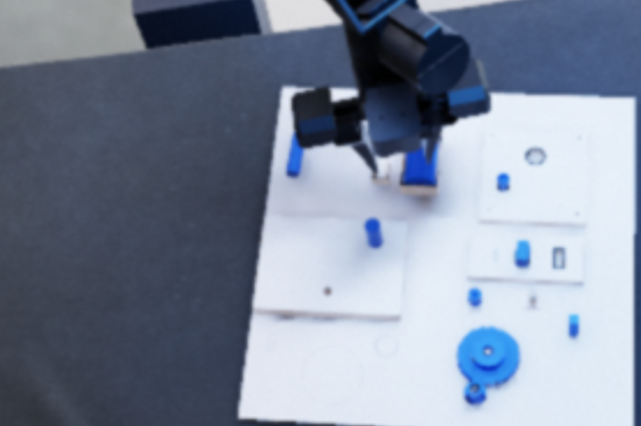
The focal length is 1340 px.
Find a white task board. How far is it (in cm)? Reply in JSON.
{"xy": [369, 350], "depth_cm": 134.0}
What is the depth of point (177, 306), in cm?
138.6
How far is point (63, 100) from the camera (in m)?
1.509
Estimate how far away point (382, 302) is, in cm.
134.7
